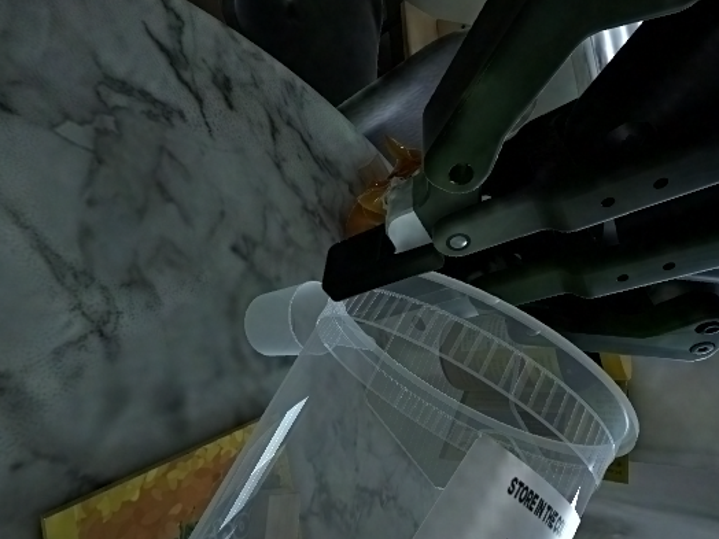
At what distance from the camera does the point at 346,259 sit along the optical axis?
12.3 centimetres

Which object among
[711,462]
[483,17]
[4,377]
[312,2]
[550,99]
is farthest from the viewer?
[550,99]

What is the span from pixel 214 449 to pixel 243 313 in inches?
3.32

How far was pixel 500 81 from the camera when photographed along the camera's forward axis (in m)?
0.07

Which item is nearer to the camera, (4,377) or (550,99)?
(4,377)

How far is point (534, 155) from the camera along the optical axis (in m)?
0.10

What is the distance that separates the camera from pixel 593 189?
0.272 feet

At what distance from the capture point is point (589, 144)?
86mm

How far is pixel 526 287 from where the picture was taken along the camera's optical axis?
0.11m

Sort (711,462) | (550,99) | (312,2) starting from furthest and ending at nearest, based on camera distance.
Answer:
1. (550,99)
2. (312,2)
3. (711,462)

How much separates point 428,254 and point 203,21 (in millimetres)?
283

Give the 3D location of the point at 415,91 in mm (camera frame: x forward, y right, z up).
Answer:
(720, 96, 318)

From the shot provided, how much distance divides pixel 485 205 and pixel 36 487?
0.713 feet

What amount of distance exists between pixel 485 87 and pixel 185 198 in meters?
0.22

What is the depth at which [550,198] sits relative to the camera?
0.09 metres

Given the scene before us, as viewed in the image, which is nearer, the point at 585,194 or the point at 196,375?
the point at 585,194

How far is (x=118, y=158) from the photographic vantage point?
22.1 cm

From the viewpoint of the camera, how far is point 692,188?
81 millimetres

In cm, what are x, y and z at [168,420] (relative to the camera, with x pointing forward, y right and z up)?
(21.5, -10.7, -8.4)

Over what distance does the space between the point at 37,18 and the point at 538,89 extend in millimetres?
260

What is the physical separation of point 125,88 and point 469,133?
0.23 metres

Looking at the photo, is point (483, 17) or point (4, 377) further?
point (4, 377)

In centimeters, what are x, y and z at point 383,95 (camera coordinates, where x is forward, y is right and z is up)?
(70.5, 3.9, 30.6)
